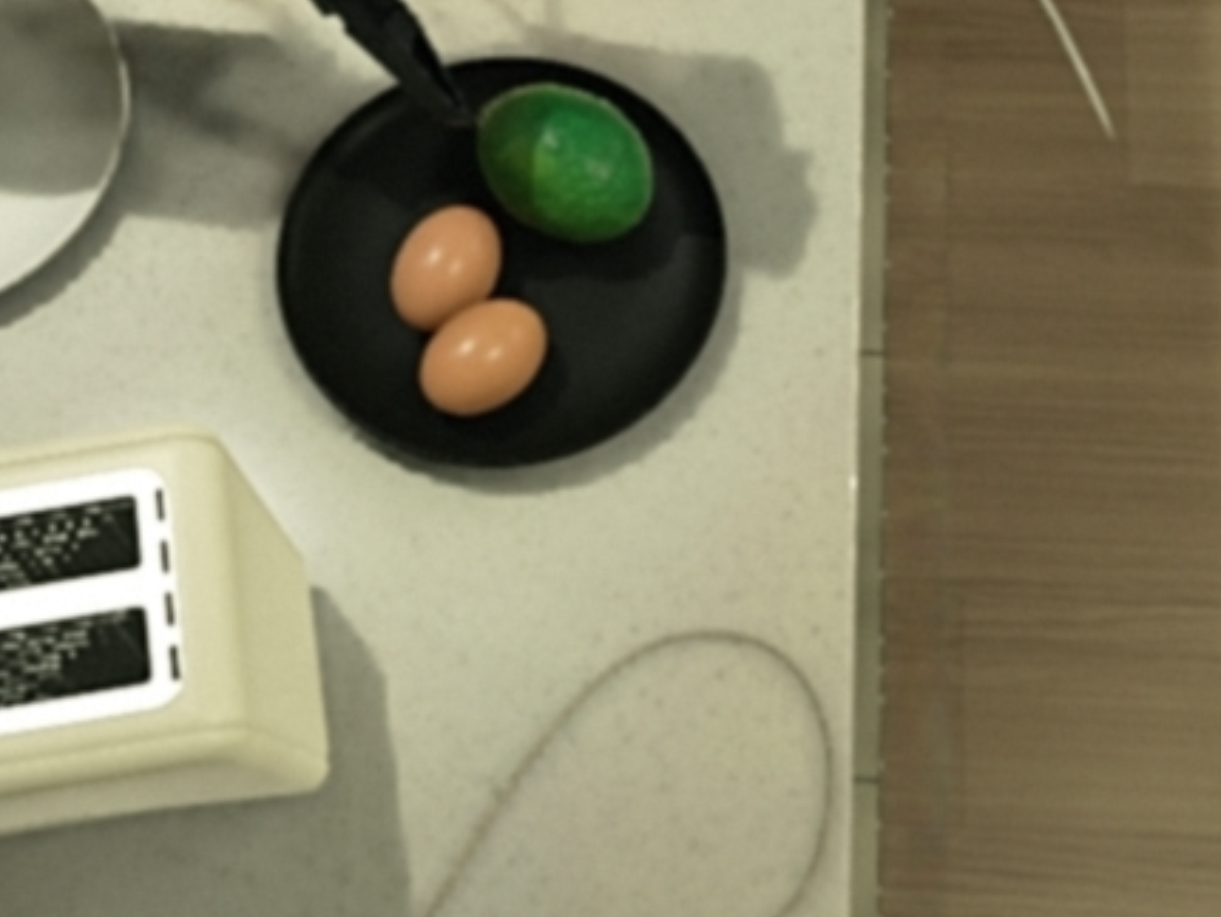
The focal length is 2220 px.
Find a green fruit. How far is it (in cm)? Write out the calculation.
Location: (546, 180)
Opposite edges: (479, 163), (649, 163)
Size in pixels = 649 - 479 = 170 px
Actual size: about 7.5 cm
Distance from the camera = focal length * actual size / size in pixels = 2220 * 7.5 / 170 = 97.9 cm
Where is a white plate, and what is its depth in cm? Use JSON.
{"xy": [52, 146], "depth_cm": 103.4}
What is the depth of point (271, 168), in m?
1.03
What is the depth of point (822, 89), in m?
1.03
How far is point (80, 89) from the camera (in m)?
1.04
